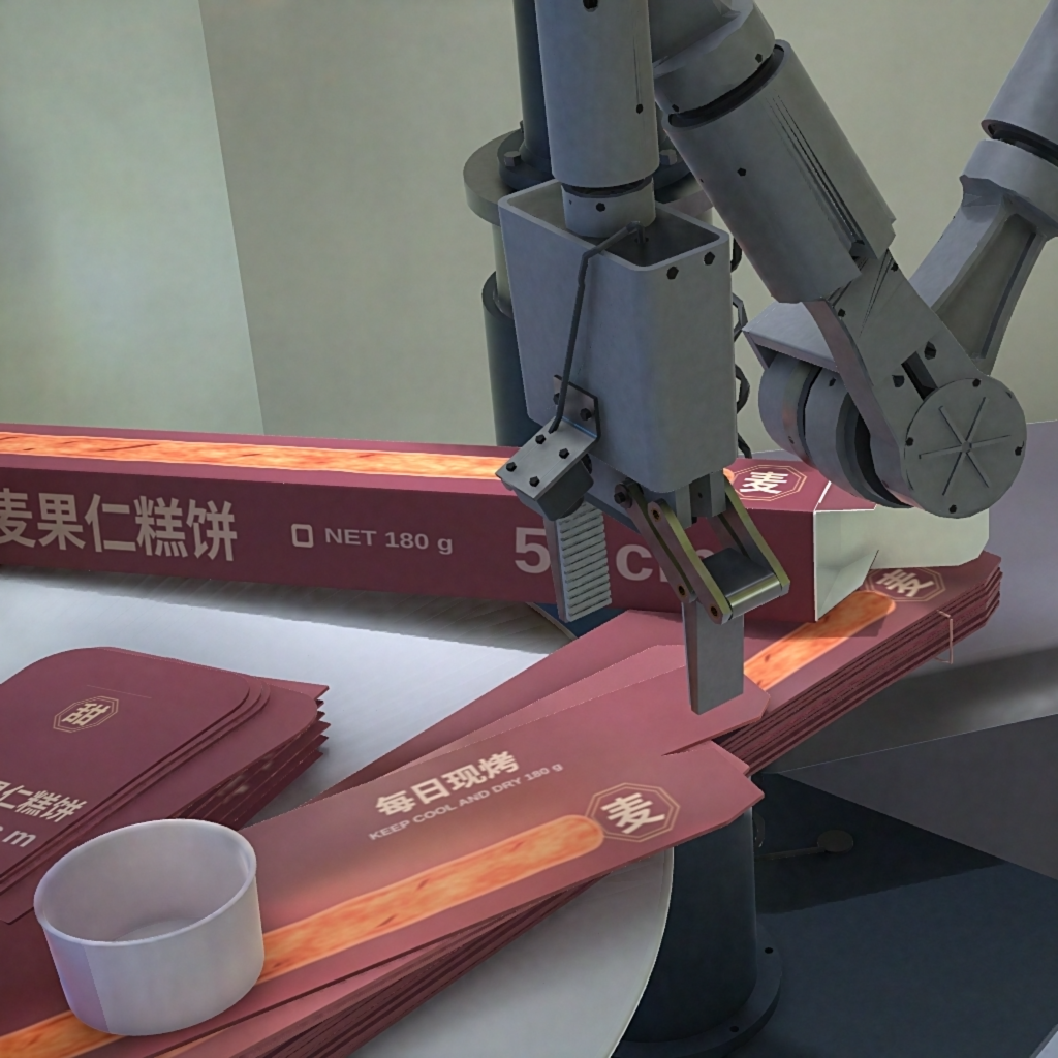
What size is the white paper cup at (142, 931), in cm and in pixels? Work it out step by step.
Actual span ≈ 8.4 cm
Edge pixels: (53, 961), (257, 893)
Span in the image = √((257 - 53)² + (961 - 893)²) = 215 px
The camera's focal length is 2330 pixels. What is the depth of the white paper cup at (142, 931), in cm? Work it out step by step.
Distance = focal length · actual span / span in the image = 2330 · 8.4 / 215 = 91.0 cm
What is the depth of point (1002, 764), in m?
2.039
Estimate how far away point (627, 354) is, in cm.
85.7
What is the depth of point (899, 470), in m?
0.945
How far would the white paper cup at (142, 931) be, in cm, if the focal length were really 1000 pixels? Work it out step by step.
Distance = focal length · actual span / span in the image = 1000 · 8.4 / 215 = 39.1 cm
